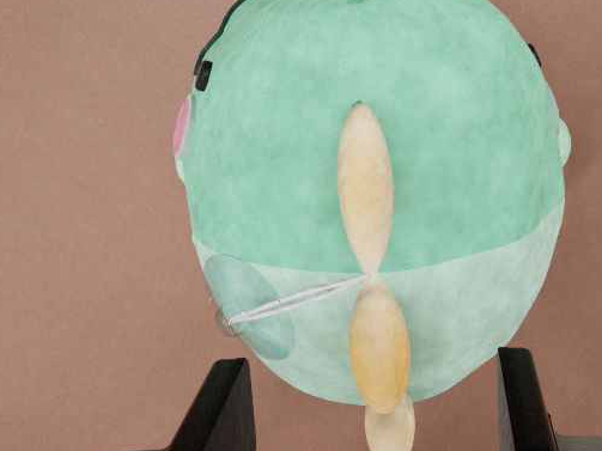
the green dinosaur plush physical width: 10.5cm
lens-to-green dinosaur plush distance: 18.5cm
